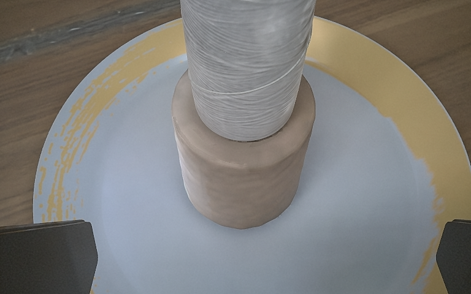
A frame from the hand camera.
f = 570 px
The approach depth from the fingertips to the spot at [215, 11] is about 93 millimetres.
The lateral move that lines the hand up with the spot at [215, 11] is 14 millimetres left.
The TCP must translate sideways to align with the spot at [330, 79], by 58 millimetres right.
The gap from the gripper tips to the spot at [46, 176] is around 249 millimetres.
